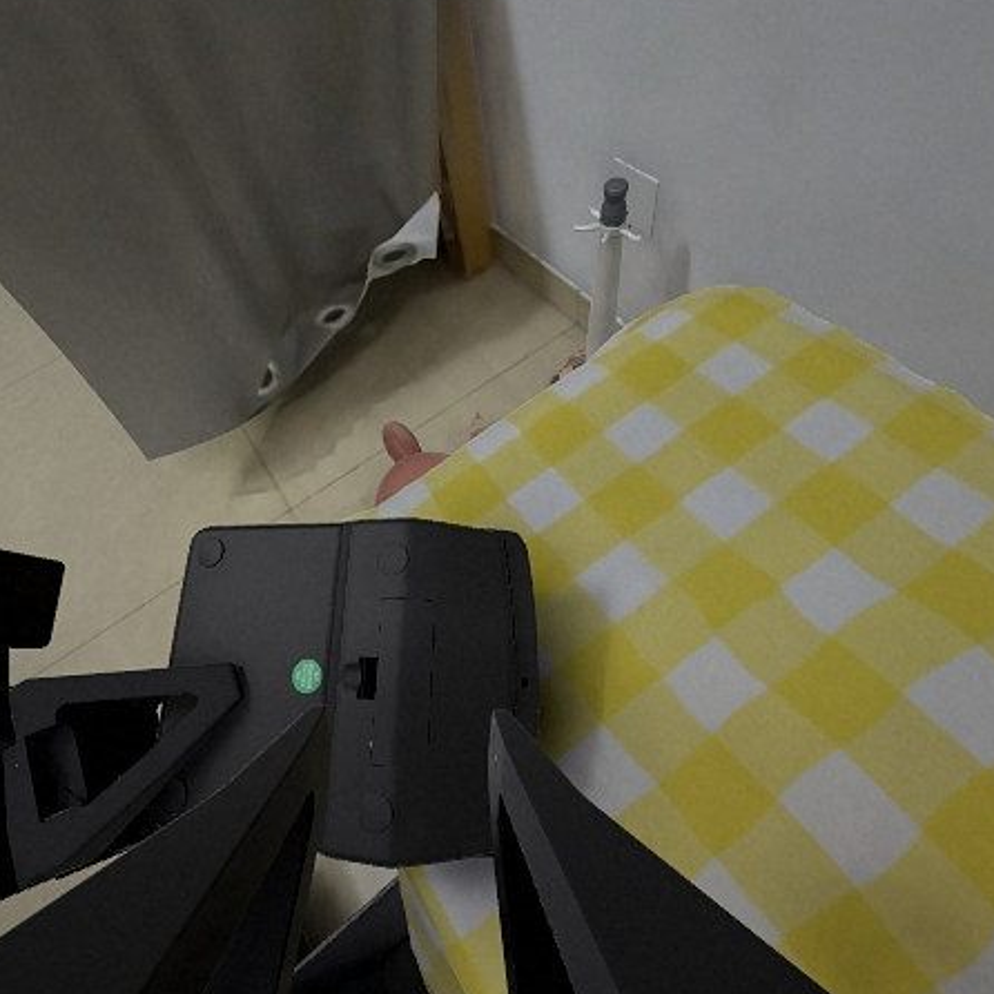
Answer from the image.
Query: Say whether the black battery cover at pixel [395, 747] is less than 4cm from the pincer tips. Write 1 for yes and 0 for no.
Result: 0
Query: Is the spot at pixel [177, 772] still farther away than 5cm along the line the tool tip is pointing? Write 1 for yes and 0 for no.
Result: 1
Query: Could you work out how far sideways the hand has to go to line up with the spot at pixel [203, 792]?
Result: Probably 8.0cm to the left.
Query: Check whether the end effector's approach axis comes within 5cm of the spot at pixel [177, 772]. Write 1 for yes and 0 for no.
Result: 0
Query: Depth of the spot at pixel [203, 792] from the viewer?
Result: 20.7cm.
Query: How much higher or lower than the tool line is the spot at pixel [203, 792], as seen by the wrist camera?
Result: Just 9.2cm down.
